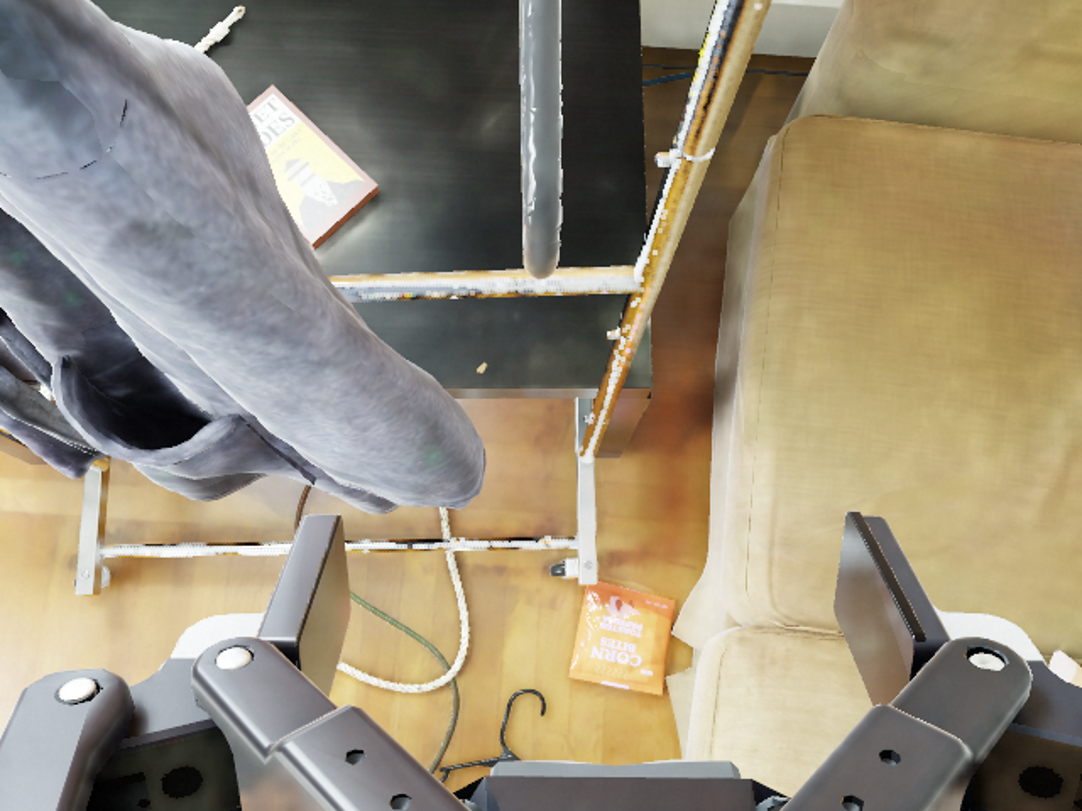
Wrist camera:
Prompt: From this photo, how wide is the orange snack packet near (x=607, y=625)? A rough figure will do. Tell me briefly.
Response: My estimate is 13 centimetres.

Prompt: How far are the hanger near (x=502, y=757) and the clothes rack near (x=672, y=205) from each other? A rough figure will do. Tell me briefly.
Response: My estimate is 112 centimetres.

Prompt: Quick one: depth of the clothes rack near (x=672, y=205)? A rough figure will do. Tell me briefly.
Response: It's 66 centimetres away.

